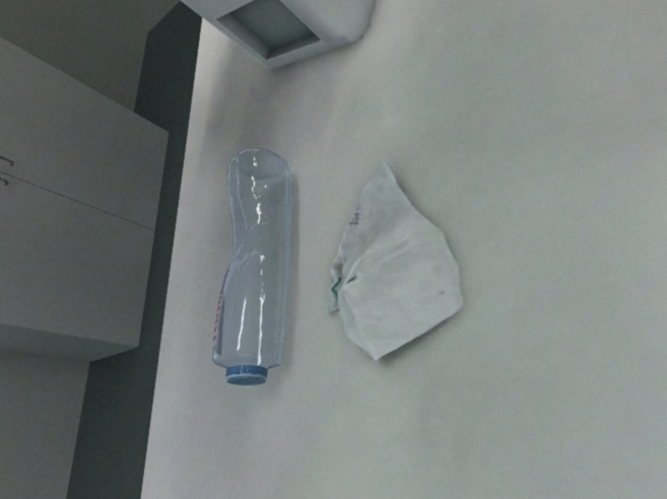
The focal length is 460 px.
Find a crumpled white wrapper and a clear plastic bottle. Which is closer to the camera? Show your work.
Crumpled white wrapper: at (385, 297), depth ≈ 31.4 cm
Clear plastic bottle: at (262, 198), depth ≈ 41.3 cm
Depths: 31.4 < 41.3
Closer to the camera: crumpled white wrapper
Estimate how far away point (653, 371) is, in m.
0.240
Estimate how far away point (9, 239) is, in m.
1.785
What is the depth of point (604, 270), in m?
0.266
